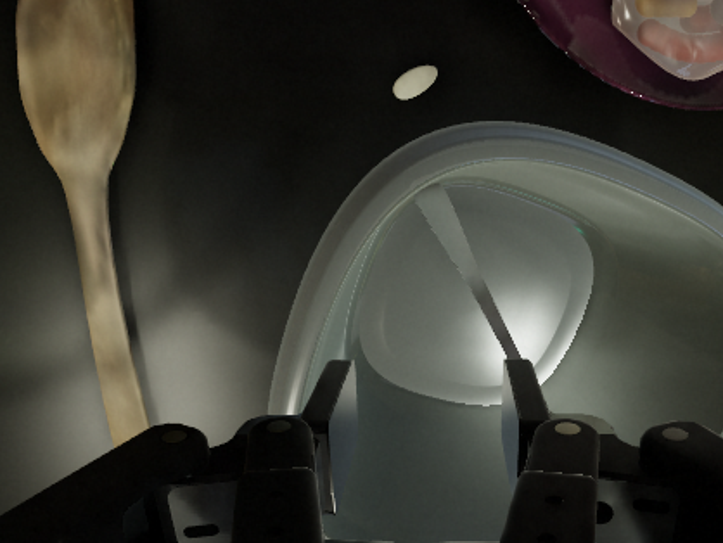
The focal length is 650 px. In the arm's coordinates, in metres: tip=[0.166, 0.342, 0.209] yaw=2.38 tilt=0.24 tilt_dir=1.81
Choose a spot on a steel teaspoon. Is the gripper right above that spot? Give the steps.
Steel teaspoon: at (455, 246)
Going straight down, the gripper lands at: (381, 255)
Offset right in the image ≈ 0.027 m
Offset up in the image ≈ 0.008 m
Image right, in the arm's axes = (cos(yaw), sin(yaw)) = (cos(2.38), sin(2.38)) = (-0.724, 0.690)
Image up, in the arm's axes = (-sin(yaw), cos(yaw)) = (-0.690, -0.724)
Move = offset right × image right + offset up × image up = 0.027 × (-0.724, 0.690) + 0.008 × (-0.690, -0.724) = (-0.025, 0.013) m
Goal = tip + move = (0.166, 0.342) + (-0.025, 0.013) = (0.141, 0.355) m
Distance to move = √((-0.025)² + 0.013²) = 0.028 m
Lined up (within 0.02 m)? 0.028 ≥ 0.02, so no
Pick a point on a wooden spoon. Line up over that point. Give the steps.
Wooden spoon: at (66, 37)
Going straight down, the gripper lands at: (381, 255)
Offset right in the image ≈ -0.116 m
Offset up in the image ≈ 0.097 m
Image right, in the arm's axes = (cos(yaw), sin(yaw)) = (cos(2.38), sin(2.38)) = (-0.724, 0.690)
Image up, in the arm's axes = (-sin(yaw), cos(yaw)) = (-0.690, -0.724)
Move = offset right × image right + offset up × image up = -0.116 × (-0.724, 0.690) + 0.097 × (-0.690, -0.724) = (0.017, -0.150) m
Goal = tip + move = (0.166, 0.342) + (0.017, -0.150) = (0.183, 0.192) m
Distance to move = √(0.017² + (-0.150)²) = 0.151 m
Lined up already (within 0.02 m)? 0.151 ≥ 0.02, so no
